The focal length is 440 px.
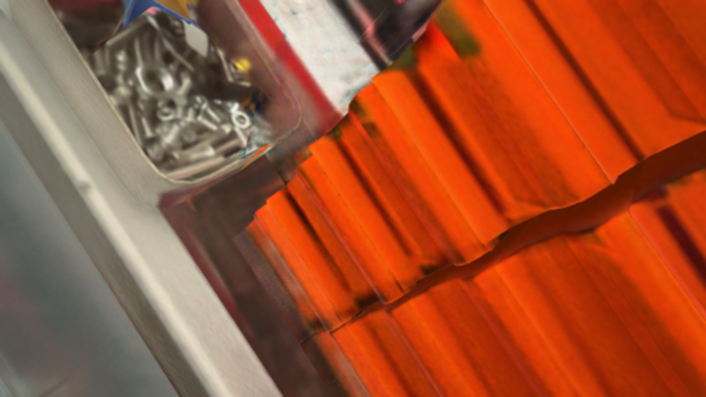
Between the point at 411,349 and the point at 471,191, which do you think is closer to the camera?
the point at 471,191

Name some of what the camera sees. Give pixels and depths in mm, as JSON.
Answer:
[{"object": "orange box", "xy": [367, 143], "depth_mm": 167}]

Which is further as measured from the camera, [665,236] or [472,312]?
[472,312]

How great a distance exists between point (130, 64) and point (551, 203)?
20.5 cm

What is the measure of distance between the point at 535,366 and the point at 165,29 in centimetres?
22.8

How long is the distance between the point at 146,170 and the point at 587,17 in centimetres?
16.9

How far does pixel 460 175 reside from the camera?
0.145m

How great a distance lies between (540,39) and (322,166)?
92 mm

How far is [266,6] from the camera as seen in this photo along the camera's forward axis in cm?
27.5

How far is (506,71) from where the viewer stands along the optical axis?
12.0cm

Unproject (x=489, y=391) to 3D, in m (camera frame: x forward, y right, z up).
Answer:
(0.171, 0.053, -0.074)

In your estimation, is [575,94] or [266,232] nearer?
[575,94]

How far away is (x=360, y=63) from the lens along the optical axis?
12.47 inches

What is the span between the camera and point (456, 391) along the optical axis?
0.174 meters

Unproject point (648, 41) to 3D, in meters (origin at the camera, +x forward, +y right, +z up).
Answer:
(0.106, 0.071, 0.038)

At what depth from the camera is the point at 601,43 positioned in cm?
11.2

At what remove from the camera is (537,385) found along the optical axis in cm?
14.9

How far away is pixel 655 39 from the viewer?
0.340ft
